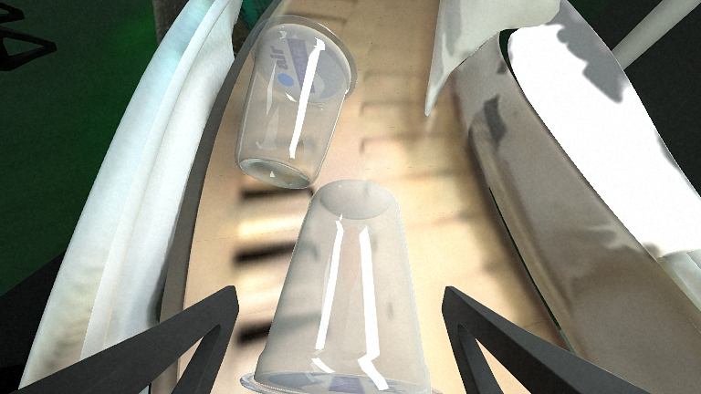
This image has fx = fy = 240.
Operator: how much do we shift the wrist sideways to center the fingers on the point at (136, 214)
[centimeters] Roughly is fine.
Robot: It's 10cm to the left.
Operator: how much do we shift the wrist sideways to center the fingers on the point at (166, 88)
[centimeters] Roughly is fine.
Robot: It's 10cm to the left.
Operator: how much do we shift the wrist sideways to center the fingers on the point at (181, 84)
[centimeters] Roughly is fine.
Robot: It's 10cm to the left.
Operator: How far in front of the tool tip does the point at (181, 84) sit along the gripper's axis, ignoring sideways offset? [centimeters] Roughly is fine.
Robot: Close to 8cm.
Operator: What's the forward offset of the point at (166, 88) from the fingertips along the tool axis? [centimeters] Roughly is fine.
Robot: That'd be 7cm.
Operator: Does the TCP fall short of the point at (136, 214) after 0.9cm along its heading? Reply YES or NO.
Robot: YES.
